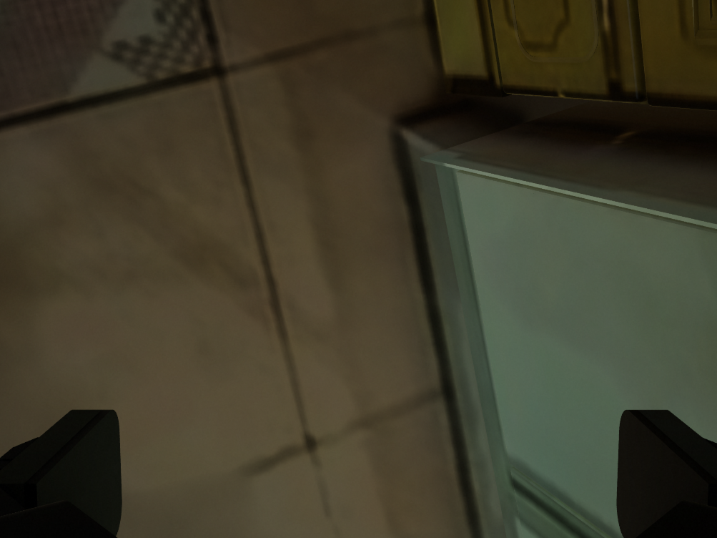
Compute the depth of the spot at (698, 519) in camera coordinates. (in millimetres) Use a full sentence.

The estimated depth of the spot at (698, 519) from the camera is 84 mm.

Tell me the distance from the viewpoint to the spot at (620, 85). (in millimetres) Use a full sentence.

In camera coordinates, the spot at (620, 85) has a depth of 803 mm.

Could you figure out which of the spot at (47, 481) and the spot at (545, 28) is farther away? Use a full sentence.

Between the spot at (47, 481) and the spot at (545, 28), the one lying at greater depth is the spot at (545, 28).

